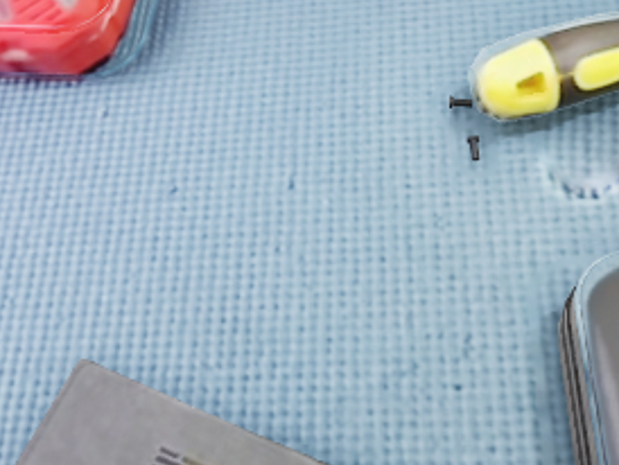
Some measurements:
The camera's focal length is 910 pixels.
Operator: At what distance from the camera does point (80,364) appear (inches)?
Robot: 10.1 inches
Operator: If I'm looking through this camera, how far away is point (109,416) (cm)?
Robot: 24.8 centimeters
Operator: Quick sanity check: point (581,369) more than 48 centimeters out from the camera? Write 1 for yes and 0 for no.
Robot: 0
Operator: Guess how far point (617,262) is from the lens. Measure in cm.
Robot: 21.9 centimeters
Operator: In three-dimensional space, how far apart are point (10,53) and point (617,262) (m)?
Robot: 0.203 meters
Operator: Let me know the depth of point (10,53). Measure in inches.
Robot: 11.8 inches
